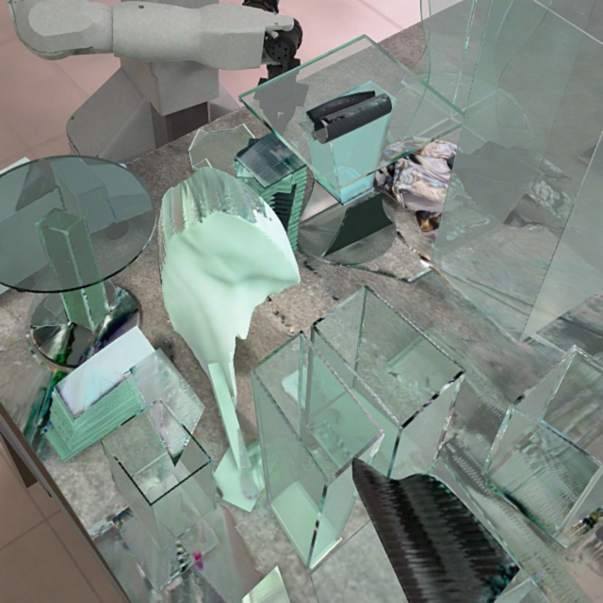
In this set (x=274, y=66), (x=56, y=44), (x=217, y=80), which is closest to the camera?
(x=56, y=44)

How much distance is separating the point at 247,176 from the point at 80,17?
43.6 cm

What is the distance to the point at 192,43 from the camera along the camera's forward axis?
1586 millimetres

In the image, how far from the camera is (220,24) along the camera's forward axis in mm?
1579

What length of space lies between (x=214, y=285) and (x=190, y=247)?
7.1 centimetres

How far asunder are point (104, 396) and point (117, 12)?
70.5 centimetres

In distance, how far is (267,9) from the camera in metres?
1.94

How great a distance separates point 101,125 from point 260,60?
0.88 m

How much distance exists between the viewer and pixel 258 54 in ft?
5.34

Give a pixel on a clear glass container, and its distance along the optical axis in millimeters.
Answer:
(161, 534), 1204 millimeters

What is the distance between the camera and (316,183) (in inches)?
63.80

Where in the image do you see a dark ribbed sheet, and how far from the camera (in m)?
(435, 562), 0.880 m

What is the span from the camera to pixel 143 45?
1.57 meters

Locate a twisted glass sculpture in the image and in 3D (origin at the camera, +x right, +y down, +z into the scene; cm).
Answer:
(237, 253), at (-9.6, -7.2, 130.4)

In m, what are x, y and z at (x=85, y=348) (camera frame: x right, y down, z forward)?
(-0.368, 0.079, 1.468)

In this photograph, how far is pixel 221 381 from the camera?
138.7cm

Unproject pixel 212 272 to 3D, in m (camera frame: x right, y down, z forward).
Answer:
(-0.140, -0.045, 1.361)

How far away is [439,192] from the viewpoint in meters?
1.68

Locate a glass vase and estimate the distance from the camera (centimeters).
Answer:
(302, 472), 103.4 centimeters

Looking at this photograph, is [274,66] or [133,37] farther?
[274,66]

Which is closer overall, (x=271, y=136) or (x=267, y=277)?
(x=267, y=277)
